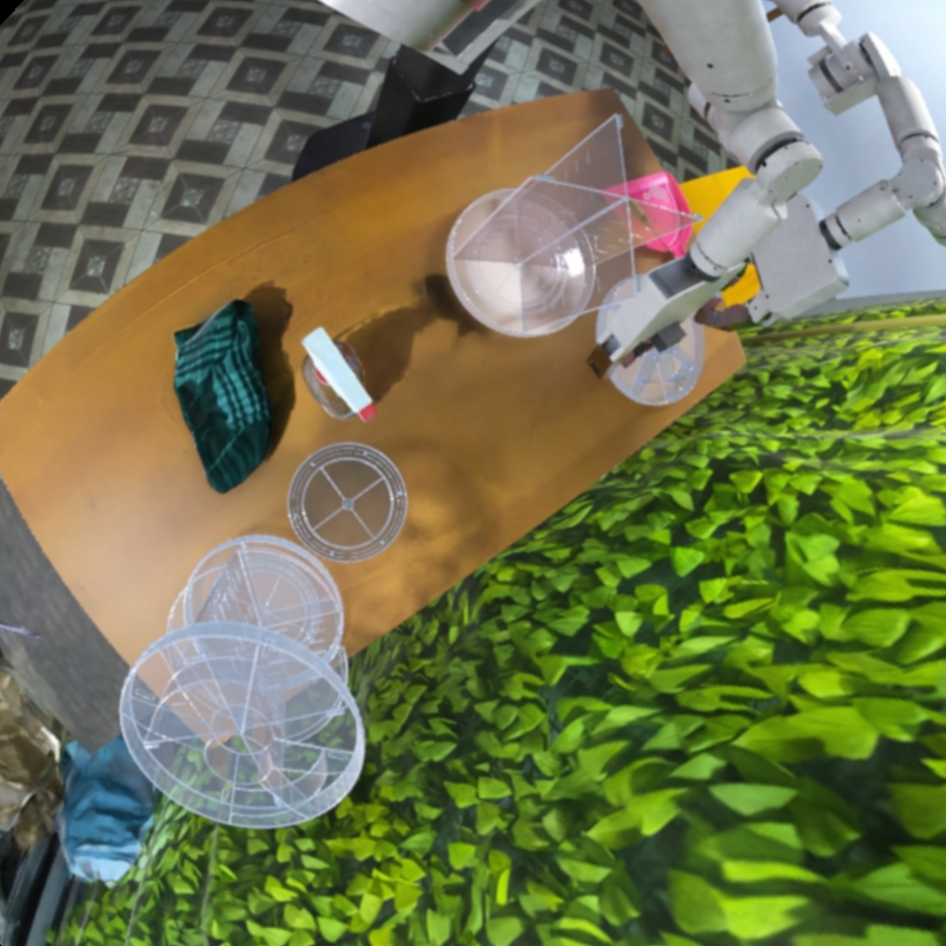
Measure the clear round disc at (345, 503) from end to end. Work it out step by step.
Actual size ~ 16.6 cm
Edge pixels: (305, 544), (390, 459)
Size in the image = sqrt((390 - 305)**2 + (544 - 459)**2) = 120 px
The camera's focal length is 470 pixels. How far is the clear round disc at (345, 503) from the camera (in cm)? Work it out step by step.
Distance from the camera = focal length * actual size / size in the image = 470 * 16.6 / 120 = 65.0 cm
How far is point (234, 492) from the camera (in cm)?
55.8
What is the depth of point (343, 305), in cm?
57.5
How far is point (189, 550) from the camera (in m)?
0.543
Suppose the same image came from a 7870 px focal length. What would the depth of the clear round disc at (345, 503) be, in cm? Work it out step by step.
Distance from the camera = focal length * actual size / size in the image = 7870 * 16.6 / 120 = 1088.7 cm
